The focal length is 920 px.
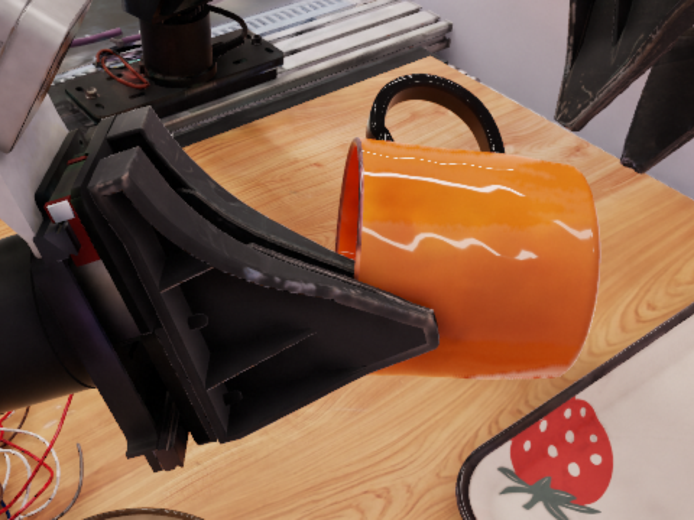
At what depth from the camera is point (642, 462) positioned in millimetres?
543

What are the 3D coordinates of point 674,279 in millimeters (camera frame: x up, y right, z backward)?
(-14, 241, -683)

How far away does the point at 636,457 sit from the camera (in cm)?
54.6

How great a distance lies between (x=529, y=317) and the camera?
318 mm

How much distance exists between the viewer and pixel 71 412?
55.7 cm

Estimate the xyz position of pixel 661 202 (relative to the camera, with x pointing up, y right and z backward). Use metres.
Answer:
(0.047, 0.257, -0.758)

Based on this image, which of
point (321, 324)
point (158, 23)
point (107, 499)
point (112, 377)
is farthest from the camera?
point (158, 23)

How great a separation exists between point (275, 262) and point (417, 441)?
29.0 centimetres

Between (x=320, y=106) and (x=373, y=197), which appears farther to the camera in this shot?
(x=320, y=106)

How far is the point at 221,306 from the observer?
30.0cm

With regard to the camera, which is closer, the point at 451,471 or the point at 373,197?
the point at 373,197

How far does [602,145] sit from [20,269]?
0.72m

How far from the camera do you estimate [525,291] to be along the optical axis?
1.032 feet

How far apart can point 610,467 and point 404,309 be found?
0.29 m

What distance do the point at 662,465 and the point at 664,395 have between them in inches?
2.29

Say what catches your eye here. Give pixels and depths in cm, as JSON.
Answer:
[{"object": "orange mug", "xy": [424, 234], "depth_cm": 31.1}]

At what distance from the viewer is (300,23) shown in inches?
38.51

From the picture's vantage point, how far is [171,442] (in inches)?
11.34
